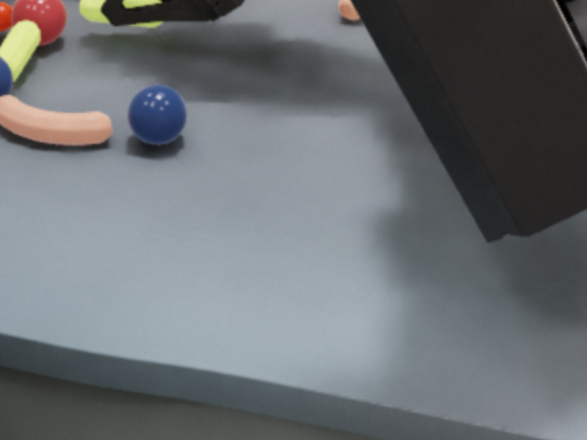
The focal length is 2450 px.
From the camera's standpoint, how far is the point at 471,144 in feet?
3.877

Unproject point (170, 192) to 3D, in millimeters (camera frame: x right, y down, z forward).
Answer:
(-70, -16, 1398)

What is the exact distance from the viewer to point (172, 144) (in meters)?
1.444

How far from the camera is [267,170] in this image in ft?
4.648

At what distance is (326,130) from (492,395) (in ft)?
0.919

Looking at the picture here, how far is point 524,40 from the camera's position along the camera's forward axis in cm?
114.5

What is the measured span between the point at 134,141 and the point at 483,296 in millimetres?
258

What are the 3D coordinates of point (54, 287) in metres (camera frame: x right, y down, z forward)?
(-0.128, 0.036, 1.316)

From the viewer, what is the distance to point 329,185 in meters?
1.402

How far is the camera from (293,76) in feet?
4.966

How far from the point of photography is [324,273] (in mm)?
1323

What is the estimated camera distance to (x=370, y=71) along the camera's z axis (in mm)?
1518

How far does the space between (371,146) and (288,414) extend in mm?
244

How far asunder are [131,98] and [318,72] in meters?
0.138
